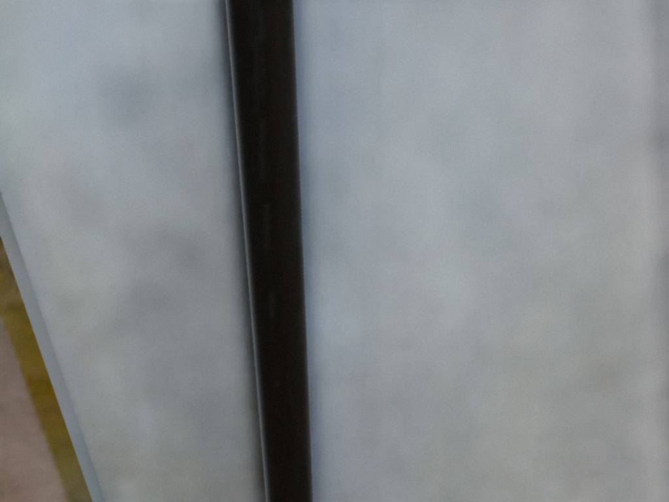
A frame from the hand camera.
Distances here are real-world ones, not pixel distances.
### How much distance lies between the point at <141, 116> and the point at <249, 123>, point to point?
0.6 inches

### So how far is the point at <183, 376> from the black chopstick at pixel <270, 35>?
1.8 inches

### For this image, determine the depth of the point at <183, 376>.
4.0 inches

